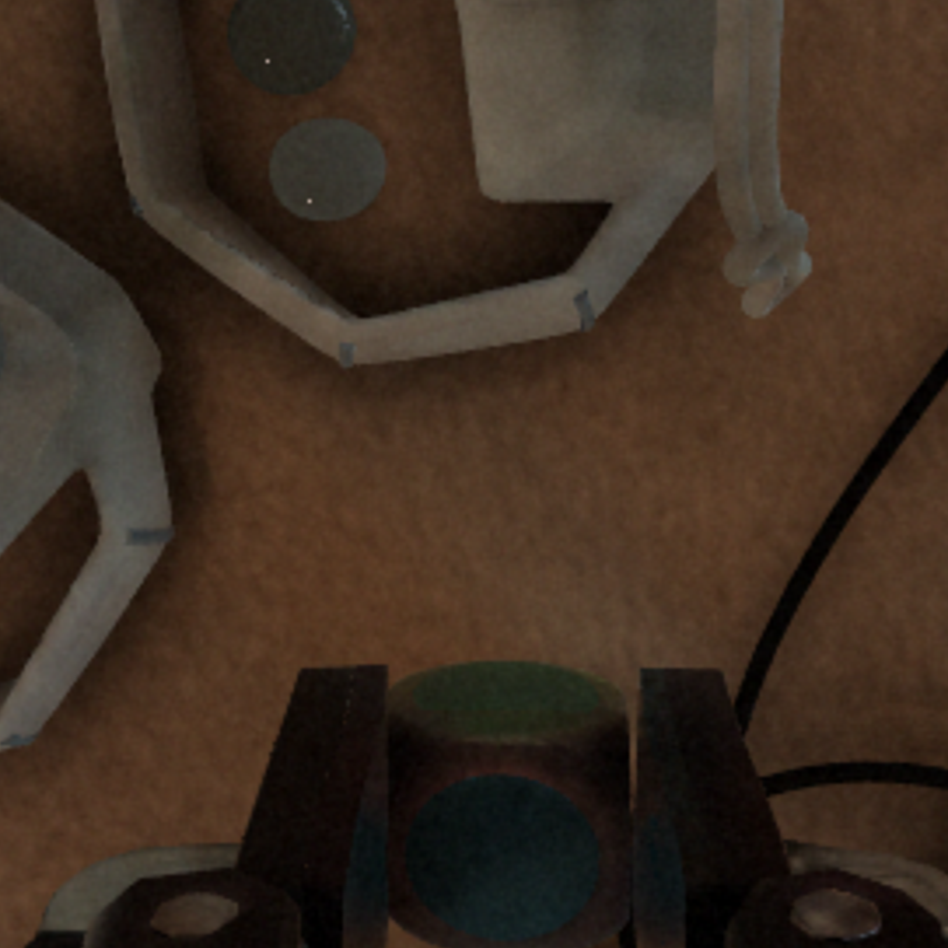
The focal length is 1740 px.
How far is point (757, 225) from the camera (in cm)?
16.8
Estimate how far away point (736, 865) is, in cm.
10.6
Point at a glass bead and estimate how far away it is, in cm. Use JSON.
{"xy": [285, 36], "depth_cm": 26.6}
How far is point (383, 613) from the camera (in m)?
0.275
